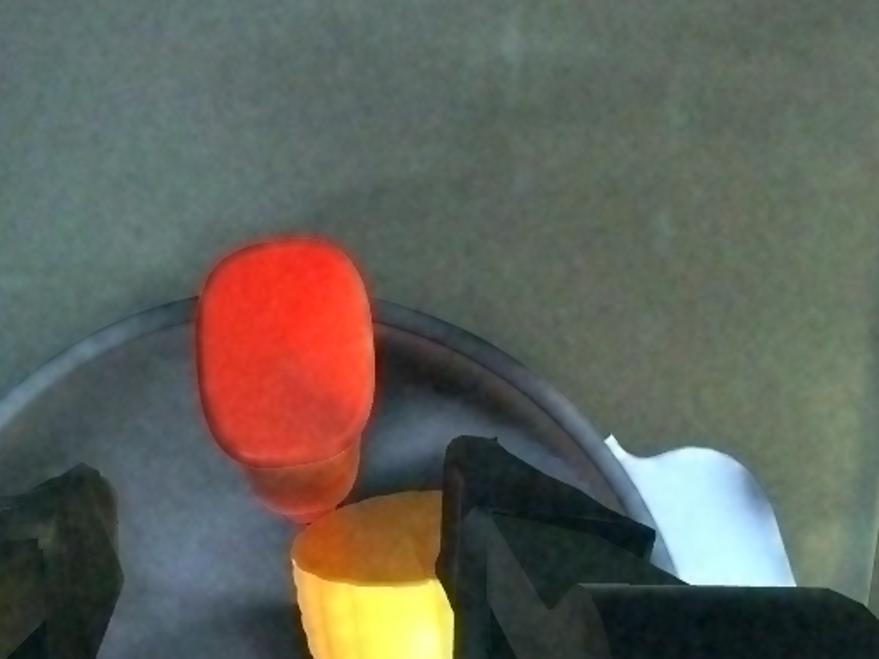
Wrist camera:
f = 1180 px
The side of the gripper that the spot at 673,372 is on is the right.
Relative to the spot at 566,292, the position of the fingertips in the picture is lower.
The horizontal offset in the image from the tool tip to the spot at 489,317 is 0.03 meters right.
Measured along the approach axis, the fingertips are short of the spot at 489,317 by 0.08 meters.
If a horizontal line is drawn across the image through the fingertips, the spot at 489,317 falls above it.
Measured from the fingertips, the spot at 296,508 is 0.03 meters away.
